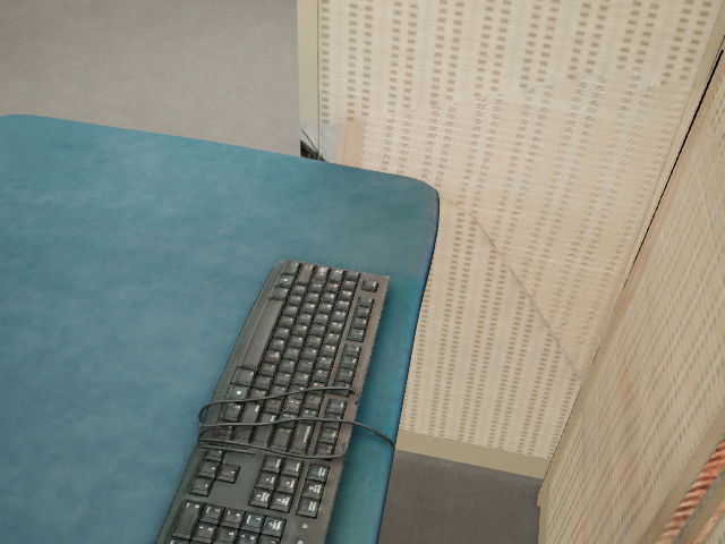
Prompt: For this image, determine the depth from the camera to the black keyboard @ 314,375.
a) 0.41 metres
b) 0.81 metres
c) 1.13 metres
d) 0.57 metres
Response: b

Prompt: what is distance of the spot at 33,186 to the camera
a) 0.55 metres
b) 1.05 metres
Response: b

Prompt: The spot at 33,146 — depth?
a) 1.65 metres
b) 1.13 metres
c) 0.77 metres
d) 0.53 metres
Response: b

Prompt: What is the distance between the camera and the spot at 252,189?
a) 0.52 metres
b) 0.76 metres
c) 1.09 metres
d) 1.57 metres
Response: c

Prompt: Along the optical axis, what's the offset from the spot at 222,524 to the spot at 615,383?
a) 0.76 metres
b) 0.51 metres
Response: b

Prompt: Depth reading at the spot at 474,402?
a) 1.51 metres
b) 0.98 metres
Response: a

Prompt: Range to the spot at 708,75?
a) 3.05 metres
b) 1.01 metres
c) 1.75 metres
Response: b

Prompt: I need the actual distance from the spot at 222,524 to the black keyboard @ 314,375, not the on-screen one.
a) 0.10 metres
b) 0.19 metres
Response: b

